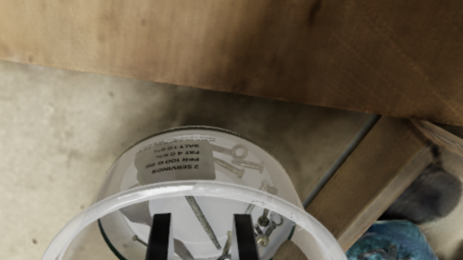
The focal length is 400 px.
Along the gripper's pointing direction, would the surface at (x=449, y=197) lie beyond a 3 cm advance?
Yes
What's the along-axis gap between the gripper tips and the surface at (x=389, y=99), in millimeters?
33
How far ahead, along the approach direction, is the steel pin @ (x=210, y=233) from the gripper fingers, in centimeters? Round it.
5
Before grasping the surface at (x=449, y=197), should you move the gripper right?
Yes
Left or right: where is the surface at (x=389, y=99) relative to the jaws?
right
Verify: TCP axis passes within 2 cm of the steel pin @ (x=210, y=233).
No
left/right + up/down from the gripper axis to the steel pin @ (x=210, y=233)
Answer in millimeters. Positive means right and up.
(5, -45)
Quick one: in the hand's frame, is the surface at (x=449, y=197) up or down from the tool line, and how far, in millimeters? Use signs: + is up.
-17
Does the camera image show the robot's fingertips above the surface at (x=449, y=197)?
No
